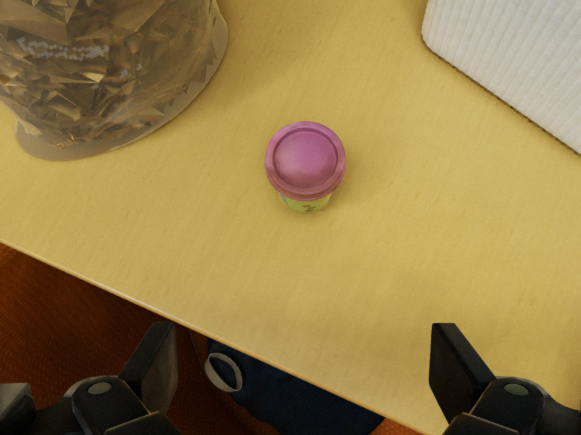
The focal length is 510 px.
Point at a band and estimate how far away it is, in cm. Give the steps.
Position in the image: (215, 378)
Opposite edges: (208, 357), (239, 389)
Size in the image = √((239 − 208)² + (389 − 357)²) = 45 px
True size ≈ 4.9 cm
Distance from the camera = focal length × true size / size in the image = 510 × 4.9 / 45 = 55.5 cm
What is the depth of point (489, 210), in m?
0.346
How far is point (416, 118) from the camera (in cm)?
36.7
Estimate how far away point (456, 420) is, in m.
0.097
